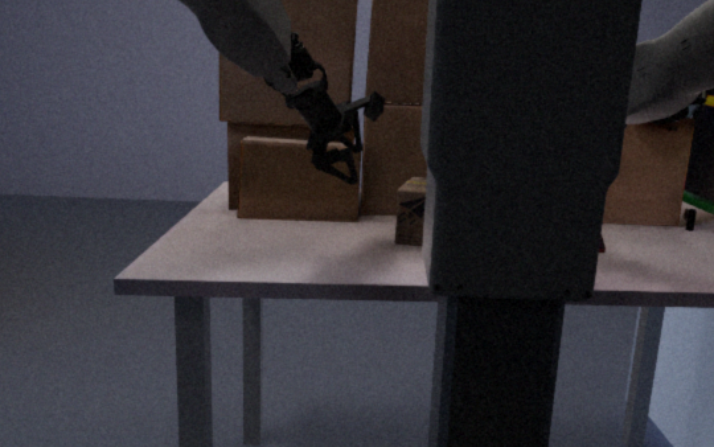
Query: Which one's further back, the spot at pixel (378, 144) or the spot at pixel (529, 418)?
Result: The spot at pixel (378, 144)
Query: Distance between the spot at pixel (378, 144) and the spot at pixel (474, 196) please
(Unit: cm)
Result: 76.1 centimeters
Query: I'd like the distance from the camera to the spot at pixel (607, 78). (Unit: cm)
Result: 58.0 centimeters
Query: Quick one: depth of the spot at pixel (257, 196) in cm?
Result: 131.3 centimeters
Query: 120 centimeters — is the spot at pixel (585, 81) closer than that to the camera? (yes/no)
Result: Yes
